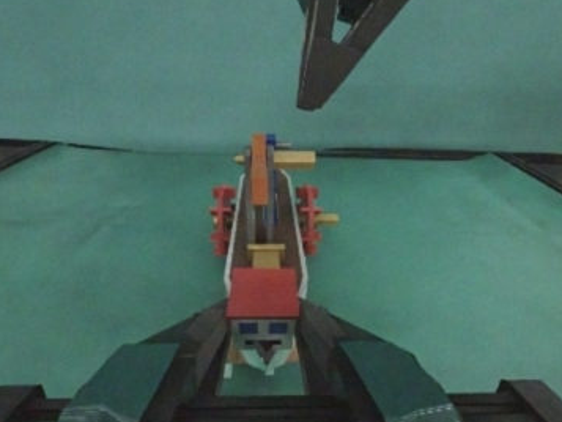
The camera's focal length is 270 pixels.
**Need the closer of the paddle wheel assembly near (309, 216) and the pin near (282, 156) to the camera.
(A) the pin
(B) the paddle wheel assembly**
A

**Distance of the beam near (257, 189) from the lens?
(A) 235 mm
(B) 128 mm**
B

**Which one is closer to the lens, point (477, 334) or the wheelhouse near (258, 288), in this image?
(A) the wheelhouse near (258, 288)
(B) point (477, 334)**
A

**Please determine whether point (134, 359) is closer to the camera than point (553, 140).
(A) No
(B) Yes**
B

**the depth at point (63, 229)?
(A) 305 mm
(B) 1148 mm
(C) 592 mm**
A

